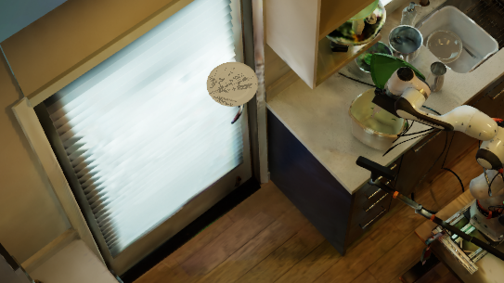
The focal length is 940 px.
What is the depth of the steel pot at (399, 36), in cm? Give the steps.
True size ≈ 18.0 cm
Edge pixels: (388, 35), (419, 48)
Apparent size = sqrt((419 - 388)^2 + (48 - 35)^2) = 34 px
Distance = focal length * true size / apparent size = 940 * 18.0 / 34 = 497.6 cm
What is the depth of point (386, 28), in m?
4.845
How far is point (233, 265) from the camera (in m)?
5.192
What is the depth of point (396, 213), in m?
5.329
